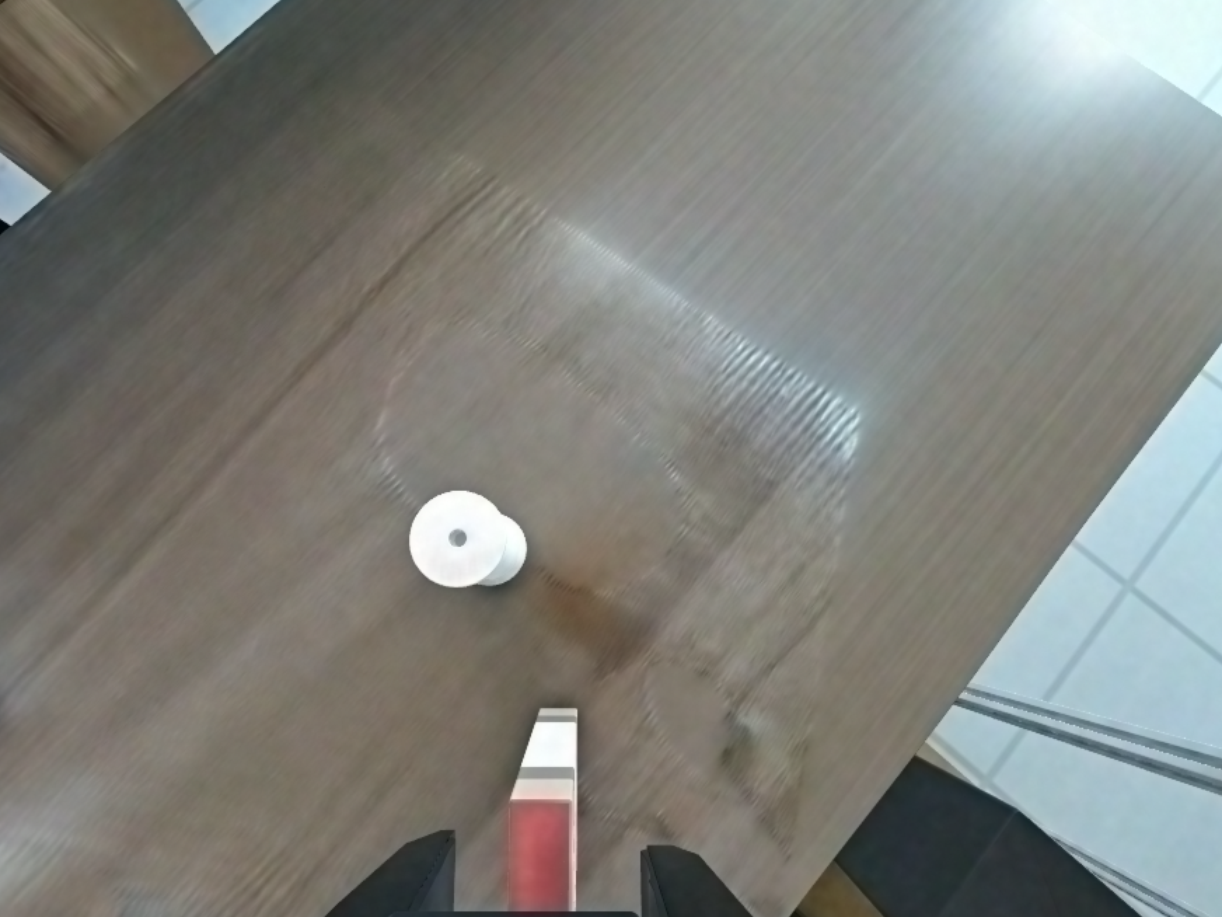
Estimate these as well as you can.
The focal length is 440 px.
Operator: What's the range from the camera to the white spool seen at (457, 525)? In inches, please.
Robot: 5.3 inches
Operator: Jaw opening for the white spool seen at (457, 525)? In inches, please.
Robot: 1.1 inches
